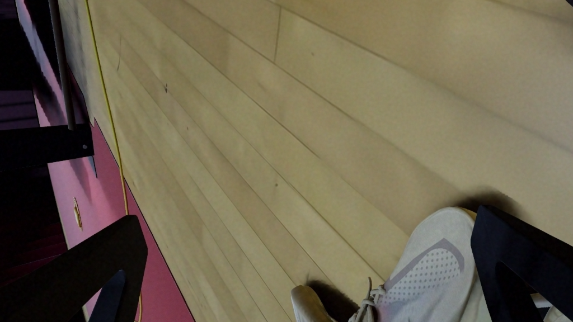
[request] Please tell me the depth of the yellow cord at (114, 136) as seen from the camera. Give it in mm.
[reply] 1359 mm
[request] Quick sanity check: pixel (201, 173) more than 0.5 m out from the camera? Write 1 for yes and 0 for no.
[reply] 1
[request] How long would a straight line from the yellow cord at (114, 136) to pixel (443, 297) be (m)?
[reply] 1.280 m
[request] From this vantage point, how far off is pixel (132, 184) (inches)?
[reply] 51.0 in
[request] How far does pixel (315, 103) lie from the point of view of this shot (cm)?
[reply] 42.7 cm
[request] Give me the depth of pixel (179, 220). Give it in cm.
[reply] 92.6 cm
